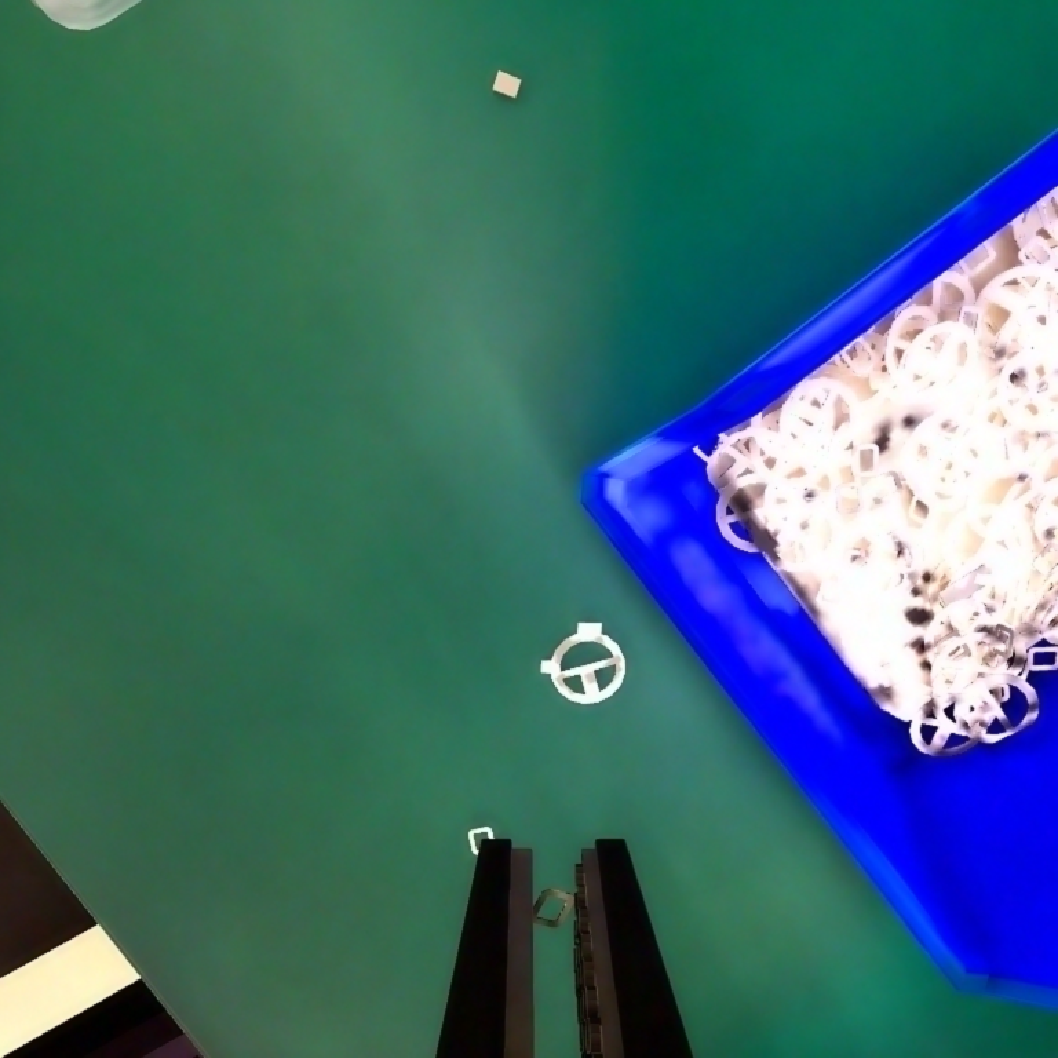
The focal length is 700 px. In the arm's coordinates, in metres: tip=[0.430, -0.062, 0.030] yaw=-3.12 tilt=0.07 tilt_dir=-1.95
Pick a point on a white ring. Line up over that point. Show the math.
White ring: at (593, 690)
Going straight down, the gripper lands at: (537, 736)
Offset right in the picture ≈ 0.012 m
Offset up in the picture ≈ 0.012 m
Picture right, in the arm's axes = (cos(yaw), sin(yaw)) = (cos(-3.12), sin(-3.12)) = (-1.000, -0.022)
Picture up, in the arm's axes = (-sin(yaw), cos(yaw)) = (0.022, -1.000)
Move = offset right × picture right + offset up × picture up = 0.012 × (-1.000, -0.022) + 0.012 × (0.022, -1.000) = (-0.012, -0.012) m
Goal = tip + move = (0.430, -0.062) + (-0.012, -0.012) = (0.418, -0.074) m
Length of the move = √((-0.012)² + (-0.012)²) = 0.017 m
Lined up to begin with (within 0.02 m)? 0.017 < 0.02, so yes
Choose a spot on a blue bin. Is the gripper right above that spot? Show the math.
Blue bin: at (976, 872)
Going straight down, the gripper lands at: (537, 736)
Offset right in the picture ≈ 0.083 m
Offset up in the picture ≈ -0.014 m
Picture right, in the arm's axes = (cos(yaw), sin(yaw)) = (cos(-3.12), sin(-3.12)) = (-1.000, -0.022)
Picture up, in the arm's axes = (-sin(yaw), cos(yaw)) = (0.022, -1.000)
Move = offset right × picture right + offset up × picture up = 0.083 × (-1.000, -0.022) + (-0.014) × (0.022, -1.000) = (-0.083, 0.012) m
Goal = tip + move = (0.430, -0.062) + (-0.083, 0.012) = (0.347, -0.050) m
Length of the move = √((-0.083)² + 0.012²) = 0.084 m
Lined up (within 0.02 m)? 0.084 ≥ 0.02, so no
